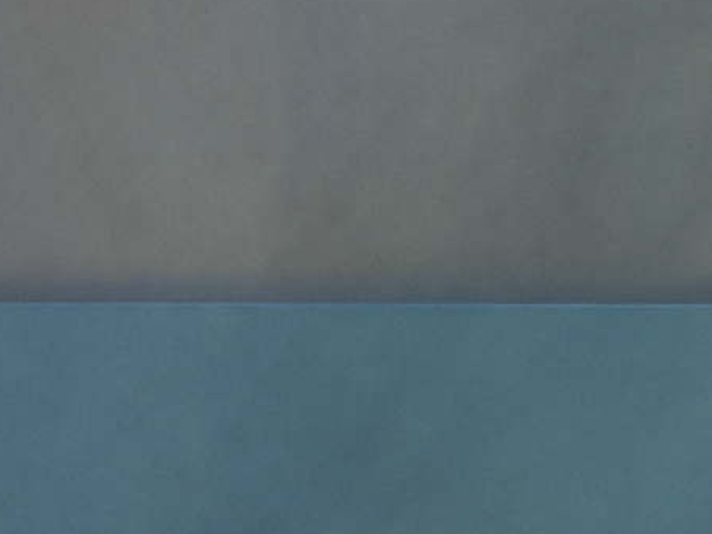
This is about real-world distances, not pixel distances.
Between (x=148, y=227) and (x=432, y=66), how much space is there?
0.024 metres

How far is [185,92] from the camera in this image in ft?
0.159

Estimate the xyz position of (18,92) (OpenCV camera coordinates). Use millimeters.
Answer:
(-23, -12, 49)

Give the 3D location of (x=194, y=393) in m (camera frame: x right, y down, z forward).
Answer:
(-0.014, 0.011, 0.058)

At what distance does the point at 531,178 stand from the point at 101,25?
31mm

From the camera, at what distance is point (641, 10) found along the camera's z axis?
45 mm

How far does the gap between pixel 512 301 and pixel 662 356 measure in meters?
0.013

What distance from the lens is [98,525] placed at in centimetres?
6.6

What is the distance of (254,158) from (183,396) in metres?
0.022

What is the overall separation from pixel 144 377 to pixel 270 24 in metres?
0.030

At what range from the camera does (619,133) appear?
0.160ft

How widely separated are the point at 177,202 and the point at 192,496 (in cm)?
2.9

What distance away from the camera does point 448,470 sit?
0.203ft

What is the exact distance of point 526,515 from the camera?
0.064m

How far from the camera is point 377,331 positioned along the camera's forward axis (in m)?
0.055

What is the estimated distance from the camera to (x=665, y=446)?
0.060 m

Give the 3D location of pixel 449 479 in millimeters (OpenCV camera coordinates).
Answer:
(9, 20, 62)

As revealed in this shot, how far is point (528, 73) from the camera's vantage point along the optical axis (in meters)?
0.047
